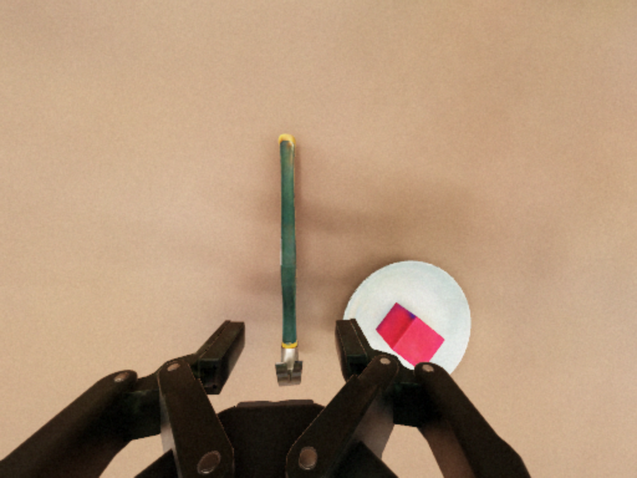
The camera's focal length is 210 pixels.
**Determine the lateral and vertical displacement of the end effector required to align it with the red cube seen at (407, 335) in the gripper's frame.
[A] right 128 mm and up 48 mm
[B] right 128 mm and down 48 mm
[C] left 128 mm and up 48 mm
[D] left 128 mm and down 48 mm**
[B] right 128 mm and down 48 mm

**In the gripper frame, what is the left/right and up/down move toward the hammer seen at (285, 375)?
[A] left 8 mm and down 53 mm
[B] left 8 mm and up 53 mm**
[A] left 8 mm and down 53 mm

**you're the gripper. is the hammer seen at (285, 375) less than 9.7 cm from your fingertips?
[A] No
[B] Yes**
[B] Yes

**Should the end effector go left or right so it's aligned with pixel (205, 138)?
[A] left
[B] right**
[A] left

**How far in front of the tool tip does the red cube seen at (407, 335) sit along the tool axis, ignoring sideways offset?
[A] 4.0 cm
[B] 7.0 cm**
[B] 7.0 cm

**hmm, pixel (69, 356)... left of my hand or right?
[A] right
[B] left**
[B] left

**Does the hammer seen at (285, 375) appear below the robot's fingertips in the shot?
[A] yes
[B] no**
[A] yes

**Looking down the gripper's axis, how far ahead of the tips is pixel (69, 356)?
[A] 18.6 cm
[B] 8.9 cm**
[B] 8.9 cm

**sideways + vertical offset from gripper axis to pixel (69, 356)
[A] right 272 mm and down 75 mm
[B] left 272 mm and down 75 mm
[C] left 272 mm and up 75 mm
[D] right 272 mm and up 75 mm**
[B] left 272 mm and down 75 mm

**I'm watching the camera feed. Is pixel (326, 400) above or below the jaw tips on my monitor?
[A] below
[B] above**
[A] below

